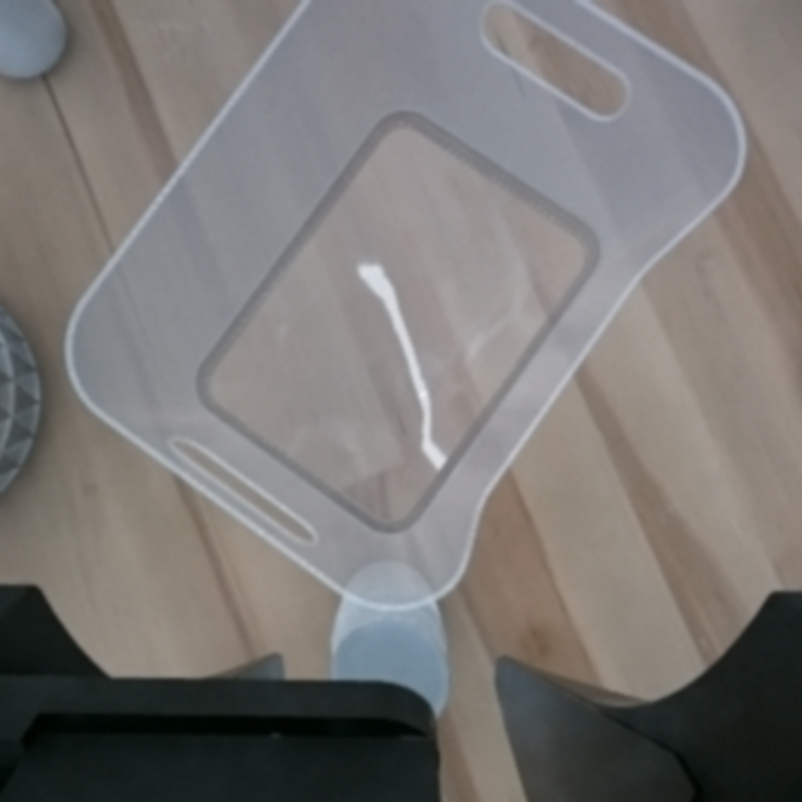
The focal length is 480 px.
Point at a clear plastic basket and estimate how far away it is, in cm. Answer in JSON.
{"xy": [278, 316], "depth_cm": 22.7}
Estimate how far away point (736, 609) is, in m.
0.217
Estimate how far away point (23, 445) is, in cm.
22.3
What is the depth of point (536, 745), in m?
0.111
